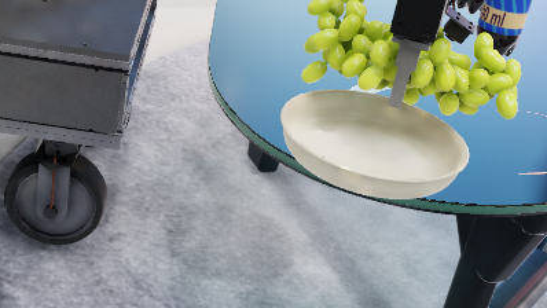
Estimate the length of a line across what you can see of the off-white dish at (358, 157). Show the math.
True size ≈ 19.3 cm
Edges: (280, 114), (457, 173)
Size in the image = √((457 − 280)² + (173 − 114)²) = 187 px
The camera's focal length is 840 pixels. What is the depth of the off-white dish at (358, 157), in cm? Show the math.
Distance from the camera = focal length × true size ÷ size in the image = 840 × 19.3 ÷ 187 = 86.7 cm
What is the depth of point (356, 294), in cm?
131.2
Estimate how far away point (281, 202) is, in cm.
152.4
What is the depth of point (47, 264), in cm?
127.3
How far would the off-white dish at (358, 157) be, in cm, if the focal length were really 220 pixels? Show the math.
Distance from the camera = focal length × true size ÷ size in the image = 220 × 19.3 ÷ 187 = 22.7 cm
